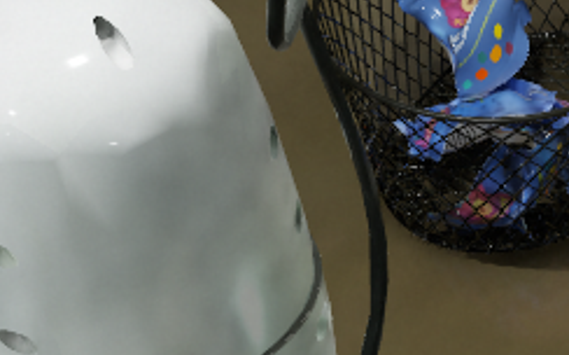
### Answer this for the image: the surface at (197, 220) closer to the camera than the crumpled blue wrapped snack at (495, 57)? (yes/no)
Yes

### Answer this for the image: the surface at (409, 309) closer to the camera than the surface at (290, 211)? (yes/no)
No

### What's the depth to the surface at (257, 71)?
About 7.5 feet

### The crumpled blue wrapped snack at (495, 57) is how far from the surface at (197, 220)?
About 2.9 feet

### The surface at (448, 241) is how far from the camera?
About 7.2 feet

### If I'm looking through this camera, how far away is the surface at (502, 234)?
About 7.1 feet

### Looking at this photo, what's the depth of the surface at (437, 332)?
About 7.1 feet

